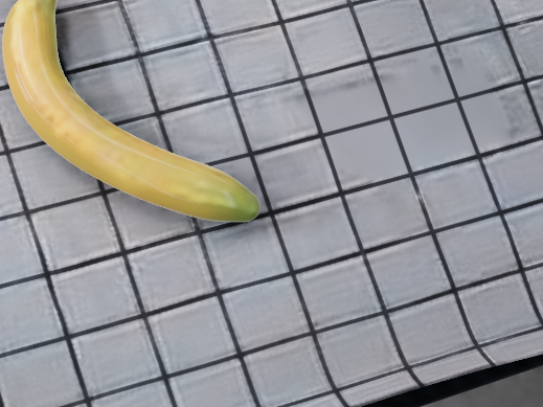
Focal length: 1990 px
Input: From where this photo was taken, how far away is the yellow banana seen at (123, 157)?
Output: 44.9 inches
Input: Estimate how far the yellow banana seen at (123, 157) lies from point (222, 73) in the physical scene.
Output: 3.9 inches
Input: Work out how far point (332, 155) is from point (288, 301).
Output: 3.9 inches
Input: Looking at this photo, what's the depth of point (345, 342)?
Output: 46.3 inches
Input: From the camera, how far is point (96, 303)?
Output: 45.0 inches
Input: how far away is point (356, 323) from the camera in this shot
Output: 46.5 inches
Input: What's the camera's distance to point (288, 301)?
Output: 46.2 inches
